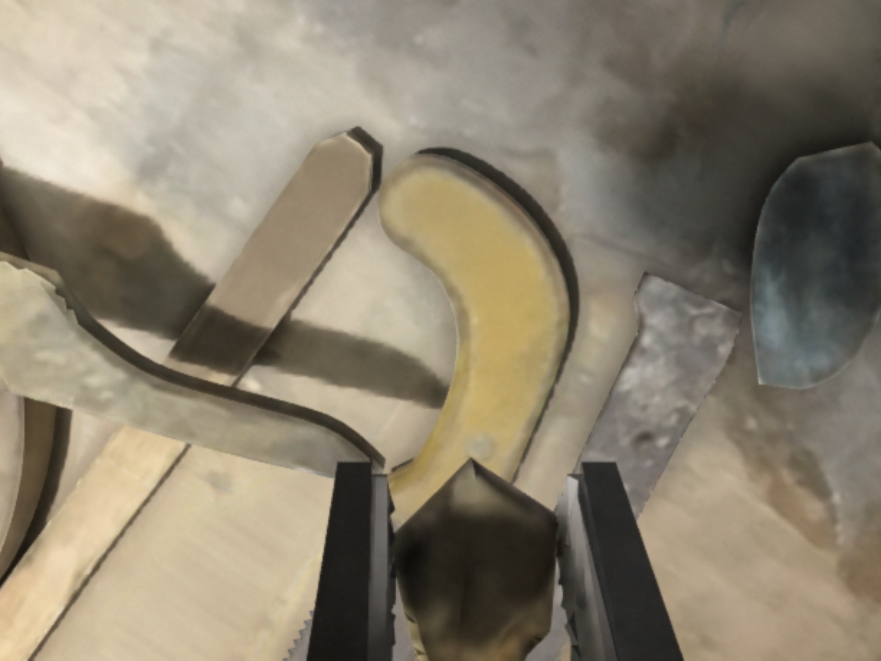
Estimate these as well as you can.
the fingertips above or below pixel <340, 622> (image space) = above
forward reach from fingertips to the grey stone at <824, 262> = 8 inches
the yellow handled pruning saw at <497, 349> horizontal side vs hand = right
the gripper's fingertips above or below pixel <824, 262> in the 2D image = below
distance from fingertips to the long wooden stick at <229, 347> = 10 inches
